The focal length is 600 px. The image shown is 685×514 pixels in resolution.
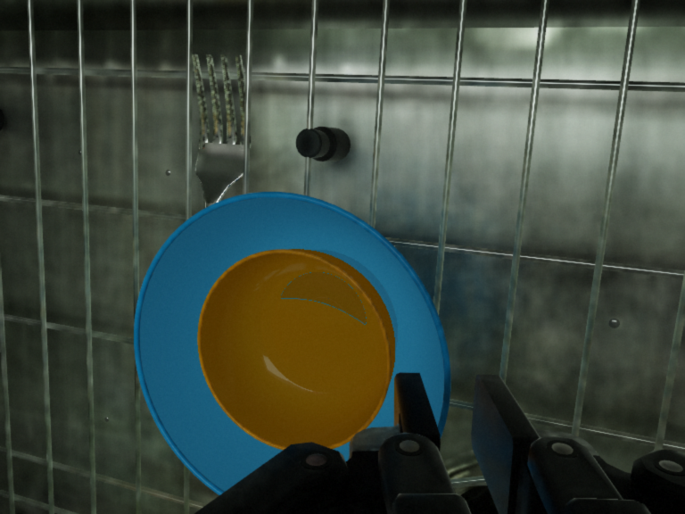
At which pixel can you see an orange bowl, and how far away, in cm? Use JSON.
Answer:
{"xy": [312, 393], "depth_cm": 24.4}

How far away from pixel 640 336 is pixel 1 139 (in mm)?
321

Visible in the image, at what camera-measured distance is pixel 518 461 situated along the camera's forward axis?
0.128 m

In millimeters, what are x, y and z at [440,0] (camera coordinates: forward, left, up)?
(234, -38, 99)

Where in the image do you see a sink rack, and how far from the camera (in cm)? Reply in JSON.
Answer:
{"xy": [332, 150], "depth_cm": 24.1}

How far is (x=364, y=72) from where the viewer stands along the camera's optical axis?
249mm

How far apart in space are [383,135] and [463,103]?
3.5 centimetres

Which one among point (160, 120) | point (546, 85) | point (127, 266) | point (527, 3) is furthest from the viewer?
point (127, 266)

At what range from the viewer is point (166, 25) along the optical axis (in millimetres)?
275

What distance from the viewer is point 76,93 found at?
298 mm

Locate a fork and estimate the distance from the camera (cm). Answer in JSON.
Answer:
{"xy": [215, 156], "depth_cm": 24.9}

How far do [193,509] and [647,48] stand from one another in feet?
0.984

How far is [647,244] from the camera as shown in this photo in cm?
22.6

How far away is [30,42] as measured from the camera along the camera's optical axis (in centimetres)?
26.6

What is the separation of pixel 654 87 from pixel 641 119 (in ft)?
0.096

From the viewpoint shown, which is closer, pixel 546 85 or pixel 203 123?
pixel 546 85

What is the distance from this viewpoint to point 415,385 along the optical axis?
6.00 inches

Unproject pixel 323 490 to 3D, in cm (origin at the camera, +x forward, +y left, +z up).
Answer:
(10.7, 0.3, -4.1)

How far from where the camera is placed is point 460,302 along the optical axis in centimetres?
25.4

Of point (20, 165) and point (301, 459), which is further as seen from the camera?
point (20, 165)
